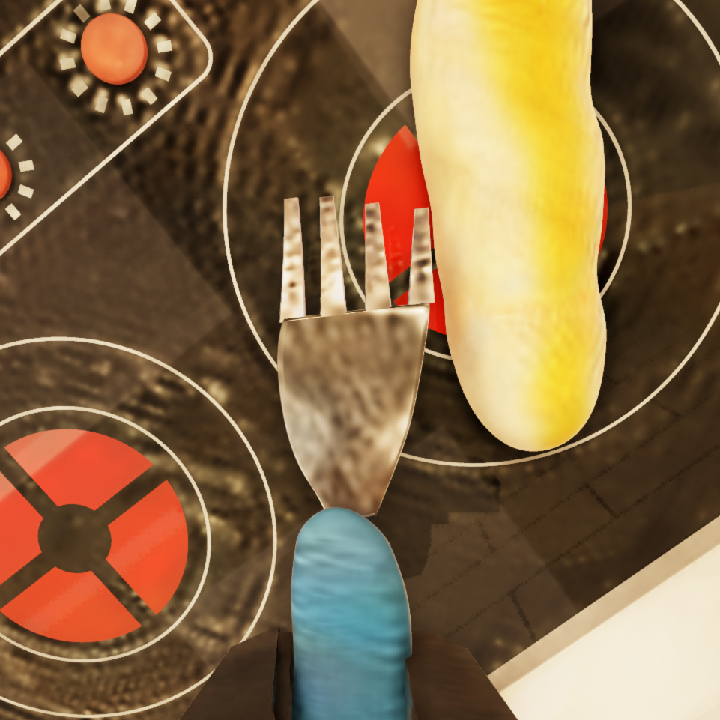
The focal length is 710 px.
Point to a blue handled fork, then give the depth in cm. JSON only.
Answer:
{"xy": [345, 631], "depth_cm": 11.5}

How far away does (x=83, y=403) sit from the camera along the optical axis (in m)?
0.154

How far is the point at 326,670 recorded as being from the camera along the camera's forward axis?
0.116 metres

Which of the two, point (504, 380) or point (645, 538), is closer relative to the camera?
point (504, 380)

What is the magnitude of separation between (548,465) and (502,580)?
29 millimetres

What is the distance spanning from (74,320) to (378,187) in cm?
7.0

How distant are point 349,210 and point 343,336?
4.1cm

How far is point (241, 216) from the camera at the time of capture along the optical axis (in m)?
0.149

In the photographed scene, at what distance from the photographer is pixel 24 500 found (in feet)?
0.516

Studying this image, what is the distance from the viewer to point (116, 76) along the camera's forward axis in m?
0.142

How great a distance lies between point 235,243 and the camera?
5.89 inches

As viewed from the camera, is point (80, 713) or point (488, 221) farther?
point (80, 713)

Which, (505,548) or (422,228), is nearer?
(422,228)

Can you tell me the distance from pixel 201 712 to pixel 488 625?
81 millimetres

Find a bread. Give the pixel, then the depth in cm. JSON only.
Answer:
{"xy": [511, 44], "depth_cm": 12.2}

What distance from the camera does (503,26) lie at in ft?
0.402

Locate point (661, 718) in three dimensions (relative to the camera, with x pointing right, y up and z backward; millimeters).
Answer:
(74, -88, -172)

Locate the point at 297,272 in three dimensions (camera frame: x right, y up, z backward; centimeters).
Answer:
(-1.0, 1.4, -11.6)

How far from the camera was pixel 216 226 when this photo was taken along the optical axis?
0.149 meters
